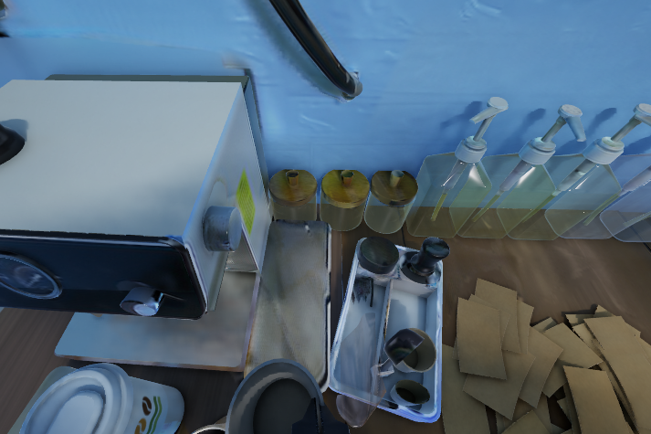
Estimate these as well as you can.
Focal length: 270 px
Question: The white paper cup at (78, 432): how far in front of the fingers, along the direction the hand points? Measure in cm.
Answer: 6.6 cm

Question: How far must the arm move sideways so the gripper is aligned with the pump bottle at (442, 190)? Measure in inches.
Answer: right 8.6 in

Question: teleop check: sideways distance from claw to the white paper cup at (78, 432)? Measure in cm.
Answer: left 20.4 cm

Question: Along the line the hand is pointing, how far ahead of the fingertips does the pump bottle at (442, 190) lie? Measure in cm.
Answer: 25.5 cm

